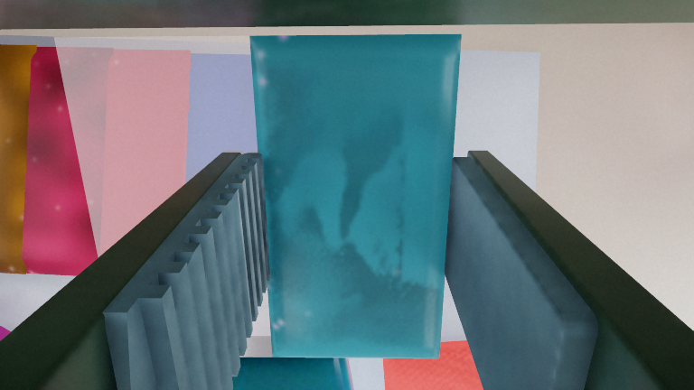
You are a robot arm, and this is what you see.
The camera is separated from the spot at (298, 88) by 7.2 centimetres.
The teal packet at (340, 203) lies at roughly 7.8 centimetres from the camera.
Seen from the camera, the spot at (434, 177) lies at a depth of 7.7 centimetres.
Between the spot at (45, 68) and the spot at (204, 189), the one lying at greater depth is the spot at (45, 68).
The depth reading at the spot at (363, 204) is 7.8 centimetres.
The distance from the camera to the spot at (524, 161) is 12.3 centimetres.
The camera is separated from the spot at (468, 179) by 6.7 centimetres.
